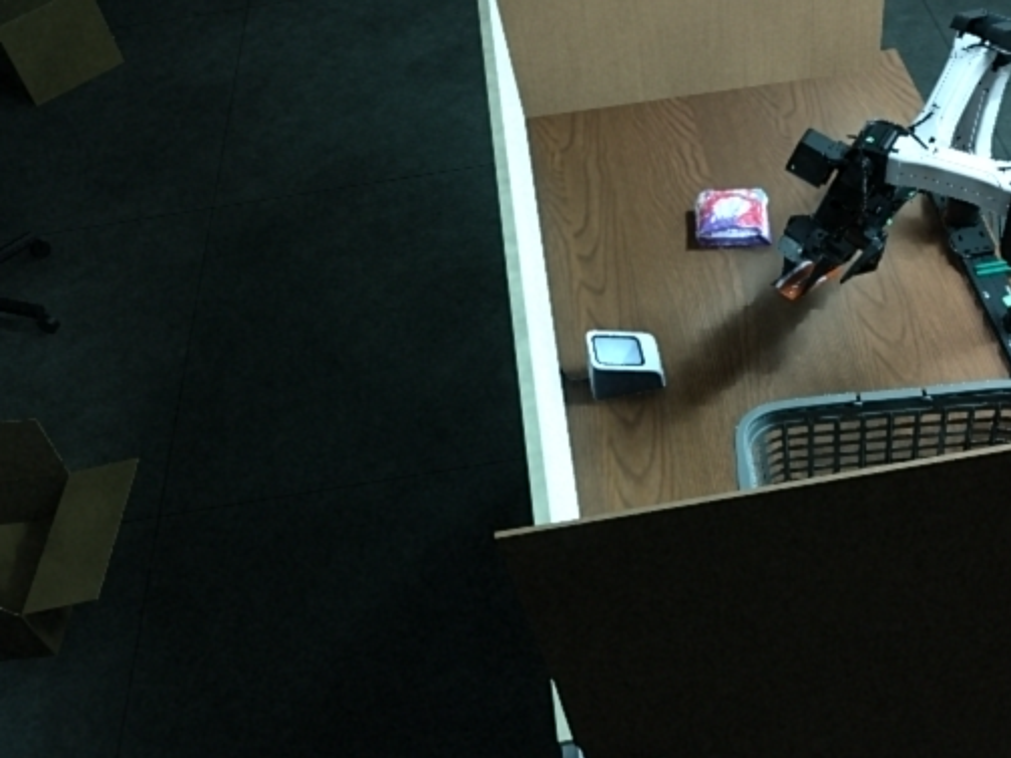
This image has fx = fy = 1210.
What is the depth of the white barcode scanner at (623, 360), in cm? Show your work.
True size: about 10.8 cm
Endpoints: (618, 332), (630, 393)
Size in the image = sqrt((630 - 618)^2 + (393 - 332)^2) = 62 px
Distance = focal length * true size / size in the image = 1210 * 10.8 / 62 = 210.8 cm
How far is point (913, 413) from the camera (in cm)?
166.7
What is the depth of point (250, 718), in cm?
256.6
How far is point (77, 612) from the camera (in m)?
2.790
